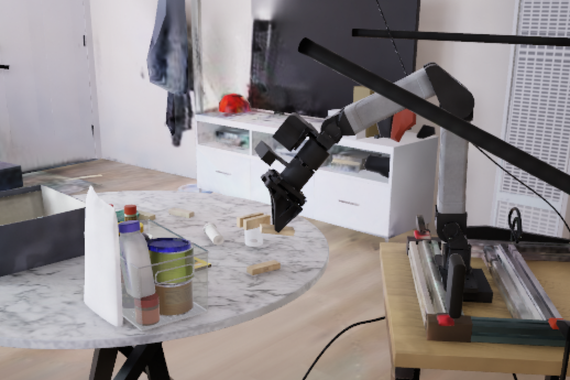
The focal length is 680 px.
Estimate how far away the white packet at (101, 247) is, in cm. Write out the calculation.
Actual span ≈ 23.5 cm
Edges: (99, 198), (104, 319)
Apparent span = √((104 − 99)² + (319 − 198)²) = 121 px
Depth = focal length × actual span ÷ apparent span = 680 × 23.5 ÷ 121 = 132.1 cm
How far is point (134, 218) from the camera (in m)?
1.368
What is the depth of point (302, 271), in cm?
154.1
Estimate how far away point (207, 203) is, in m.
2.065
